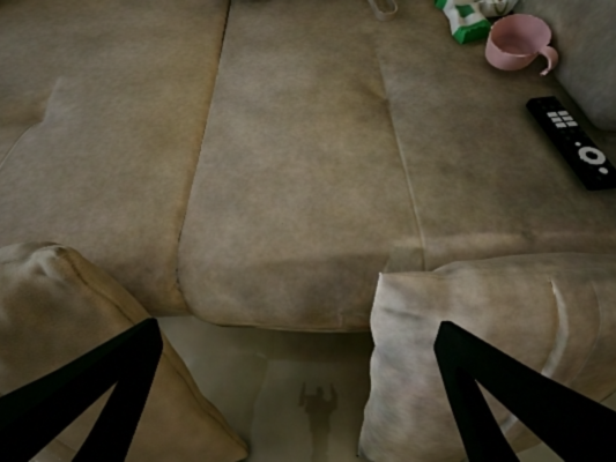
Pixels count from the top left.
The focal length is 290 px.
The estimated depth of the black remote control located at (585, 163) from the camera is 36.1 centimetres.
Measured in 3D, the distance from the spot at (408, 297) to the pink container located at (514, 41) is 52.2 centimetres.
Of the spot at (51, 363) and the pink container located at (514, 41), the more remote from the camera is the pink container located at (514, 41).
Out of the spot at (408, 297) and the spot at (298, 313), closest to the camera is the spot at (408, 297).
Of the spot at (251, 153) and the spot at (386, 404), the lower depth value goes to the spot at (386, 404).
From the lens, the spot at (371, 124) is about 43.2 centimetres away.
